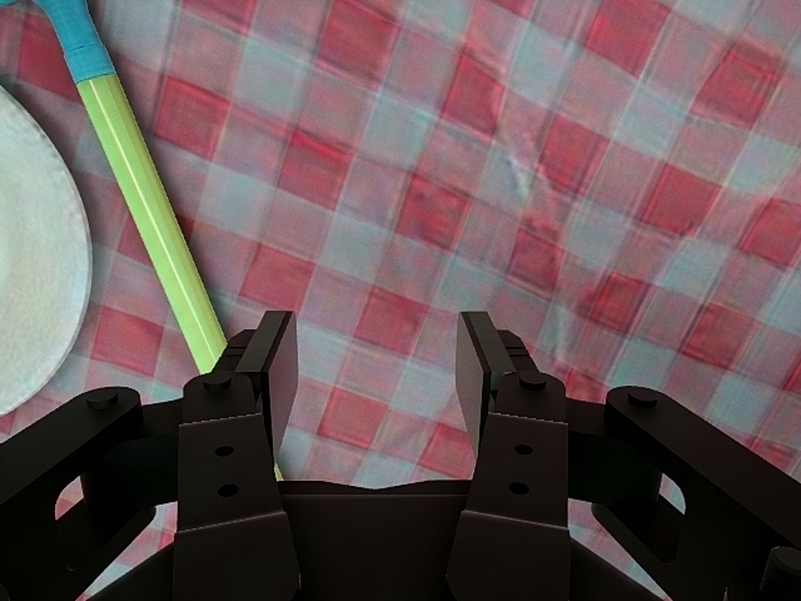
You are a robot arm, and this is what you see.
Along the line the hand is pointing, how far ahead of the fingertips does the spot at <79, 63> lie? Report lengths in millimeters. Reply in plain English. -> The axial distance from the jaws to the spot at <79, 63> is 149 millimeters.
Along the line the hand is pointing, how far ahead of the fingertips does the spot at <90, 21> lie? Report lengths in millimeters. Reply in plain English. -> The axial distance from the jaws to the spot at <90, 21> is 158 millimeters.
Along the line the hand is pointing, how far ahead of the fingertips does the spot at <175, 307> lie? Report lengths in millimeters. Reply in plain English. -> The axial distance from the jaws to the spot at <175, 307> is 145 millimeters.
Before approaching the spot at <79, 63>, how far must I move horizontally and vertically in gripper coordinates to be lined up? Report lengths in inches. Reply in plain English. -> The in-plane displacement from the gripper axis to the spot at <79, 63> amounts to 5 inches left and 3 inches up.
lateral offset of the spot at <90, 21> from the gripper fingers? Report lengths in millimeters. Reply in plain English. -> Compared with the fingertips, the spot at <90, 21> sits off to the side by 123 millimeters left.
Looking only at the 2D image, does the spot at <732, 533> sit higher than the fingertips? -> No.
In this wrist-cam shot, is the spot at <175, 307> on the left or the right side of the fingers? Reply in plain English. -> Horizontally, the spot at <175, 307> is offset from the gripper to the left.
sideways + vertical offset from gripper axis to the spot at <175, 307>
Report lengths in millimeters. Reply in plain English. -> To center the spot at <175, 307> on the tool axis, the gripper moves 98 millimeters left and 41 millimeters down.
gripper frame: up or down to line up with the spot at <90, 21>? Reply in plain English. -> In the gripper frame, the vertical direction toward the spot at <90, 21> is up.
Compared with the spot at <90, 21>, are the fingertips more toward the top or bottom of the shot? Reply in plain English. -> The fingertips are closer to the bottom edge than the spot at <90, 21>.
